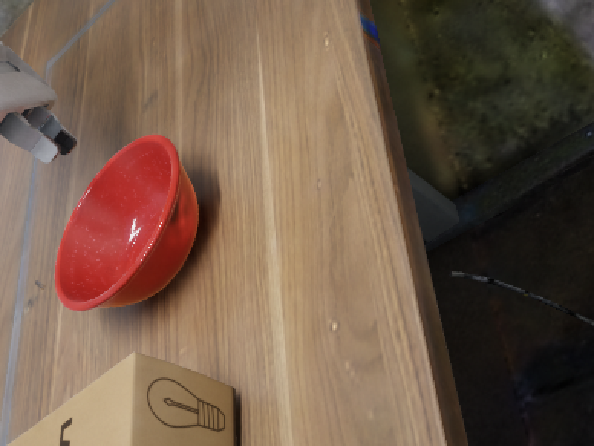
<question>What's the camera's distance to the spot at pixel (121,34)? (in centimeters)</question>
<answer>113.2</answer>
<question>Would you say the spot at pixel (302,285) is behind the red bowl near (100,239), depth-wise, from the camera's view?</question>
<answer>no</answer>
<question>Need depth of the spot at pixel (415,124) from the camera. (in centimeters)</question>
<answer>170.4</answer>
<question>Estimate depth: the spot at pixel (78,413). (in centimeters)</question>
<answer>62.4</answer>
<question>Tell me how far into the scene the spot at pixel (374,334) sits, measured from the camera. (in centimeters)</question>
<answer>58.9</answer>
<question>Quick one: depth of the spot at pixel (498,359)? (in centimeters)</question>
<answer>162.7</answer>
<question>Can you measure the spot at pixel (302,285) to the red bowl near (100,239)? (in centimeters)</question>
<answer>26.8</answer>
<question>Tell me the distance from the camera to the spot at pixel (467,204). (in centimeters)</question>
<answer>181.4</answer>
